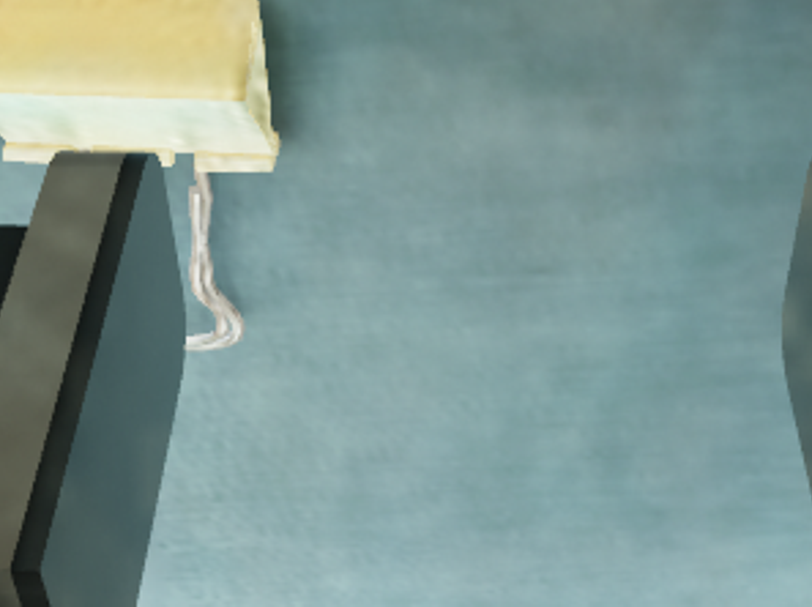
Is the gripper pointing at the yellow binder clip tightly enough, meaning within 4 centimeters? (yes/no)
No.
What's the spacing between the jaw tips and pixel (184,444)? Reply in plain English.
From the end effector fingertips to pixel (184,444) it is 12.9 centimeters.
Would the tool's pointing direction hit within 3 centimeters of pixel (340,211)? (yes/no)
No.
Left or right of the claw is pixel (91,50)? Reply in plain English.
Pixel (91,50) is positioned to the gripper's left.
the depth at the yellow binder clip? Reply in plain English.
The estimated depth of the yellow binder clip from the camera is 17.5 centimeters.
